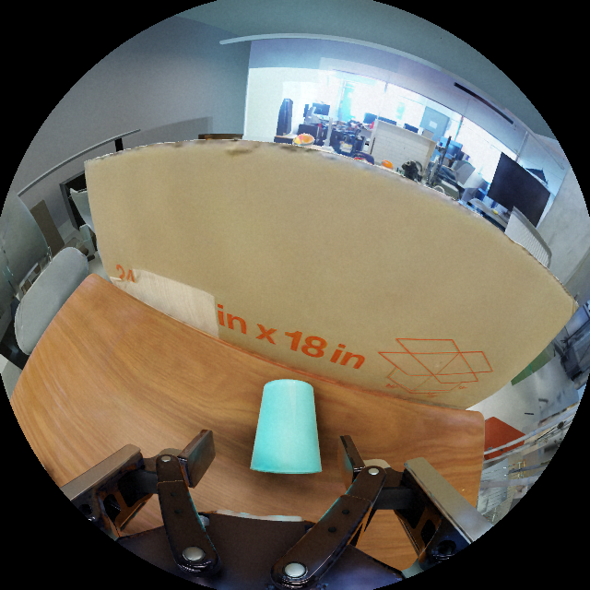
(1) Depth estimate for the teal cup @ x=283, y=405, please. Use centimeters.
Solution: 12.6 centimeters
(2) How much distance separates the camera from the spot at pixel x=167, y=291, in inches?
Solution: 8.3 inches
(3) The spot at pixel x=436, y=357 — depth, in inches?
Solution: 6.6 inches
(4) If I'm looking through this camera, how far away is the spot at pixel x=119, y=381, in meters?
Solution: 0.143 meters
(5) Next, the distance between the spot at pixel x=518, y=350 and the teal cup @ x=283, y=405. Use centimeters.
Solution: 25.5 centimeters
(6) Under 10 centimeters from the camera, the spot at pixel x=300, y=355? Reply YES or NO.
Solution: NO
